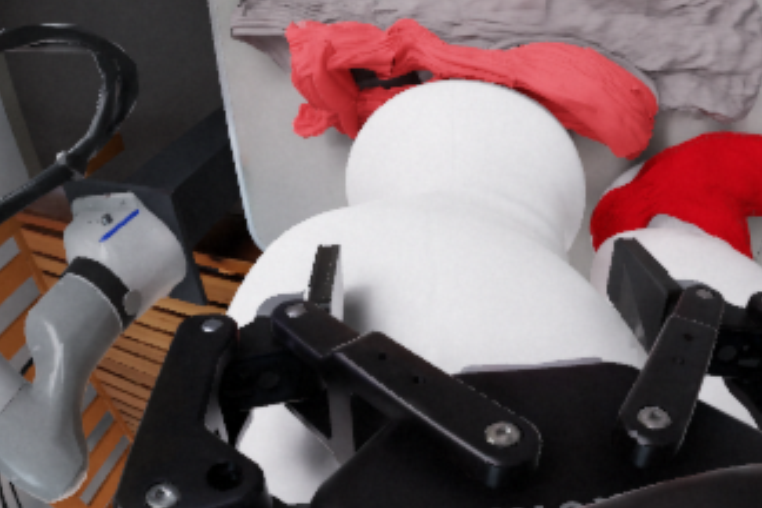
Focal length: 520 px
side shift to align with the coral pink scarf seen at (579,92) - 4.1 inches to the right
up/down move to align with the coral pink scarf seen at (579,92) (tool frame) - 1.2 inches up
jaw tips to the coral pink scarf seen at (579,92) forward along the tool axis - 7.5 inches
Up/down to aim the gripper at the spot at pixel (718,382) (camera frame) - down
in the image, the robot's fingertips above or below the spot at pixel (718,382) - above
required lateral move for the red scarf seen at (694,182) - right
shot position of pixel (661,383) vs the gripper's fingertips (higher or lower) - lower
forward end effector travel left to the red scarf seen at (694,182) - 8.4 inches
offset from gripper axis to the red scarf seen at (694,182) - 9.1 inches to the right, 1.6 inches down
